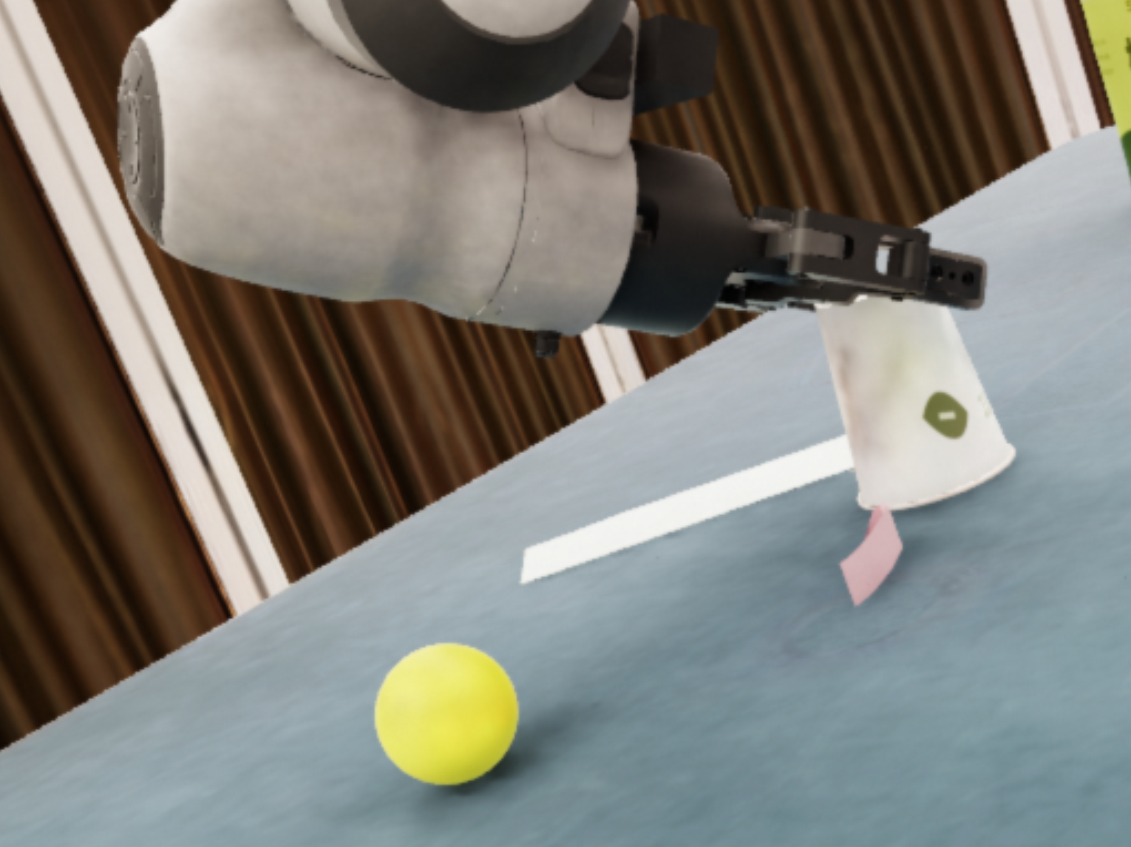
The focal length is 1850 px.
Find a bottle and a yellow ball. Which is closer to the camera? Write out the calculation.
Bottle: at (1123, 5), depth ≈ 120.9 cm
Yellow ball: at (435, 732), depth ≈ 64.1 cm
Depths: 64.1 < 120.9
Closer to the camera: yellow ball
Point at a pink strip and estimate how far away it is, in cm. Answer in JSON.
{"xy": [883, 550], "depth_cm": 73.0}
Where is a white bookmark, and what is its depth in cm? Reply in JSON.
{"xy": [823, 457], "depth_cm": 93.2}
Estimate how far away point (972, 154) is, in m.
2.044
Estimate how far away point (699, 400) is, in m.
1.185
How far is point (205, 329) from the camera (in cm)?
154.9
